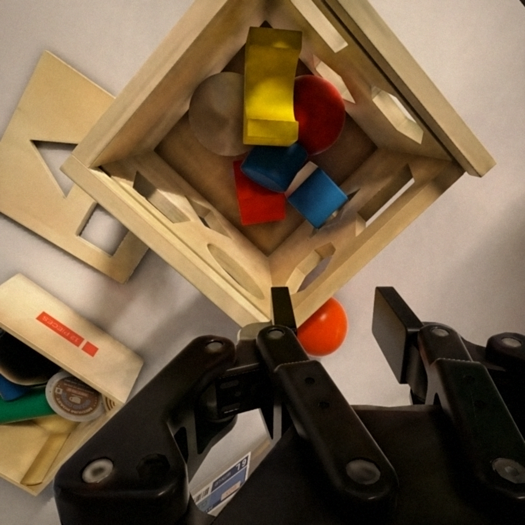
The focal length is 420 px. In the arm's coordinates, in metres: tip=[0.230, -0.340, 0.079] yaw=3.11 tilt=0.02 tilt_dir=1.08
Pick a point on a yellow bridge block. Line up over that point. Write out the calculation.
Yellow bridge block: at (276, 82)
Spot straight below the gripper: (295, 214)
Error right in the image ≈ -0.018 m
Error up in the image ≈ 0.093 m
Image right, in the arm's axes = (cos(yaw), sin(yaw)) = (cos(3.11), sin(3.11)) = (-1.000, 0.032)
Image up, in the arm's axes = (-sin(yaw), cos(yaw)) = (-0.032, -1.000)
Move = error right × image right + error up × image up = -0.018 × (-1.000, 0.032) + 0.093 × (-0.032, -1.000) = (0.015, -0.094) m
New position = tip + move = (0.230, -0.340) + (0.015, -0.094) = (0.245, -0.434) m
Length of the move = √(0.015² + (-0.094)²) = 0.095 m
Lined up already (within 0.02 m)? 0.095 ≥ 0.02, so no
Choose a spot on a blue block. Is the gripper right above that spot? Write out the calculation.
Blue block: at (281, 169)
Spot straight below the gripper: (295, 214)
Error right in the image ≈ -0.014 m
Error up in the image ≈ 0.042 m
Image right, in the arm's axes = (cos(yaw), sin(yaw)) = (cos(3.11), sin(3.11)) = (-1.000, 0.032)
Image up, in the arm's axes = (-sin(yaw), cos(yaw)) = (-0.032, -1.000)
Move = error right × image right + error up × image up = -0.014 × (-1.000, 0.032) + 0.042 × (-0.032, -1.000) = (0.013, -0.042) m
New position = tip + move = (0.230, -0.340) + (0.013, -0.042) = (0.243, -0.382) m
Length of the move = √(0.013² + (-0.042)²) = 0.044 m
Lined up (within 0.02 m)? 0.044 ≥ 0.02, so no
